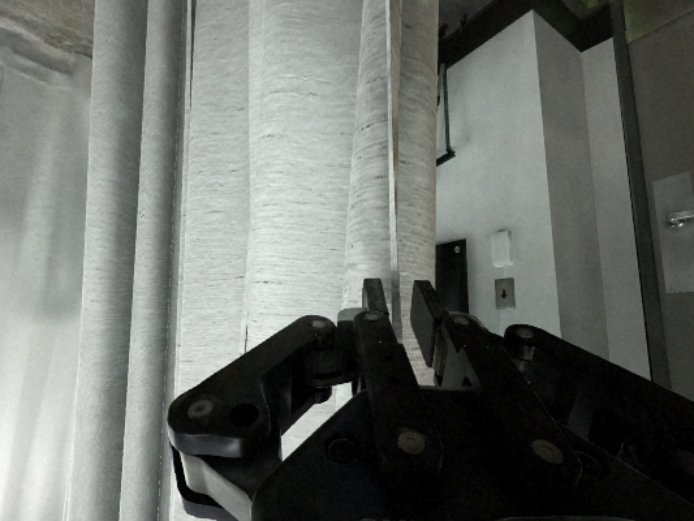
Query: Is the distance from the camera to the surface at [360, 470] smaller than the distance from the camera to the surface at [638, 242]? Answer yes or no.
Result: Yes.
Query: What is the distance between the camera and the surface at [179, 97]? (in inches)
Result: 32.0
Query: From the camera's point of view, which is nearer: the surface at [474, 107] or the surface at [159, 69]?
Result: surface at [159, 69]
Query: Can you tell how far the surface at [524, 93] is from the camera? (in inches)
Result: 55.7
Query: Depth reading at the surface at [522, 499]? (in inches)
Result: 2.7
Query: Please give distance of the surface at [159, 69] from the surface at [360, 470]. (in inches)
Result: 36.5
